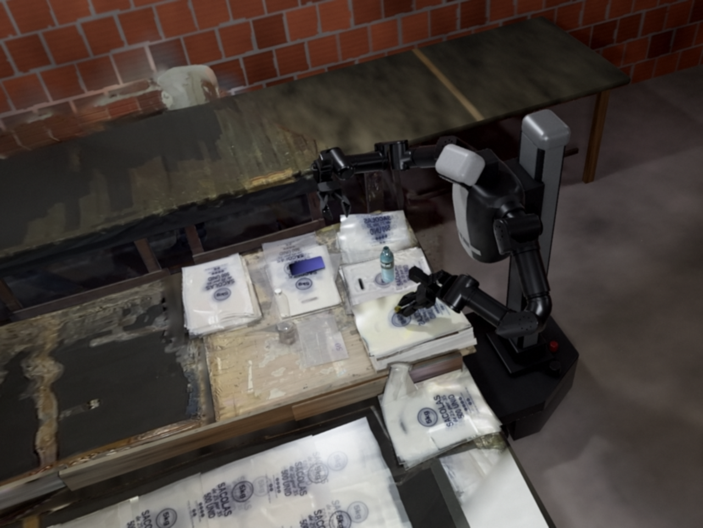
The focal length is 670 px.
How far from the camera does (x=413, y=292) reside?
2.462 metres

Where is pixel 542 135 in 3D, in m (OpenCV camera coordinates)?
(0.621, -0.416, 2.166)

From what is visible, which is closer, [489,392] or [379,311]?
[379,311]

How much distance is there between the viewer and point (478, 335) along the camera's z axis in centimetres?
313.9

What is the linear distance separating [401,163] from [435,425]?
1031 millimetres

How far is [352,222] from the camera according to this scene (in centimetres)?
300.5

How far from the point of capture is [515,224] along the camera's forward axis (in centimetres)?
212.6

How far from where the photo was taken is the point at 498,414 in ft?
9.292

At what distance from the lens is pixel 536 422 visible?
9.721 ft

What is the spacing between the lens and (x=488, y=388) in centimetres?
293.0

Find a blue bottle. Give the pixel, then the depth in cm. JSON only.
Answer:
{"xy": [388, 257], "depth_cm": 267.4}

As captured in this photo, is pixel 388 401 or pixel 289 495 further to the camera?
pixel 388 401

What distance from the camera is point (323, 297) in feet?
9.048

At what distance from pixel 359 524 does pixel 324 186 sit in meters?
1.184

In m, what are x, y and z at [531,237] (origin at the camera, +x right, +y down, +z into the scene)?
(0.580, -0.084, 2.152)

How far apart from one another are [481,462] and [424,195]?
2.224 m

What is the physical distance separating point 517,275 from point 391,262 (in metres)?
0.509

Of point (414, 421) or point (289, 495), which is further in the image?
point (414, 421)
